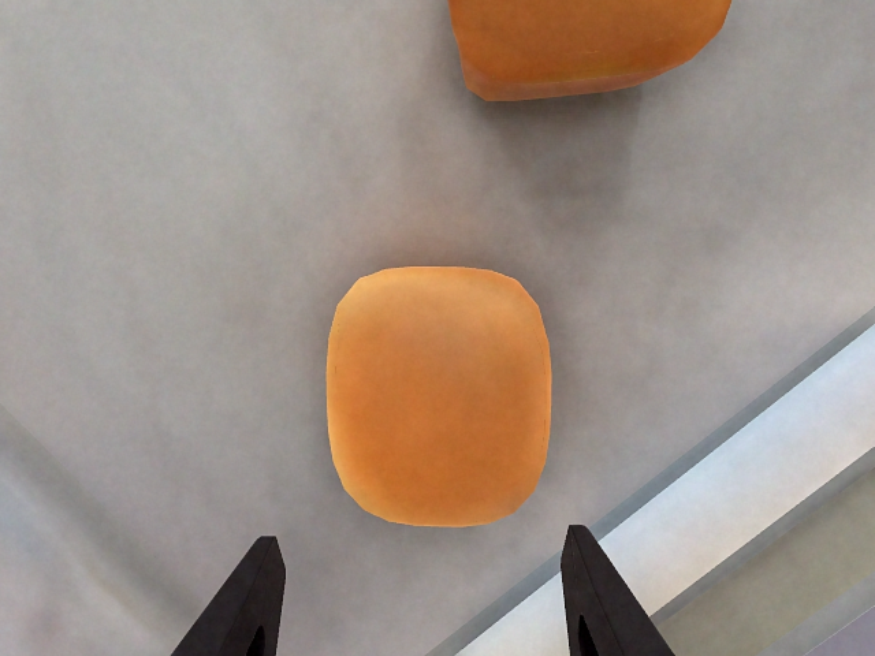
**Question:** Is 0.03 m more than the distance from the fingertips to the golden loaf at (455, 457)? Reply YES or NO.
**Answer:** YES

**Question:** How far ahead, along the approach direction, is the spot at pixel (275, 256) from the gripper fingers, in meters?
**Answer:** 0.074 m forward.

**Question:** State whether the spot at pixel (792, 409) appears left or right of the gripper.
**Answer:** Should be right.

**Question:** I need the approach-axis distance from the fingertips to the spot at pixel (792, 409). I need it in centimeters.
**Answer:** Roughly 4.8 cm ahead of the tips.

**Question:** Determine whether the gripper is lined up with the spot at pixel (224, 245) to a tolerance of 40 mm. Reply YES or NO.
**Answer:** NO

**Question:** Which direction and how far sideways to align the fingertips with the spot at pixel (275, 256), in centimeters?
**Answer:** My estimate is 4.2 cm to the left.

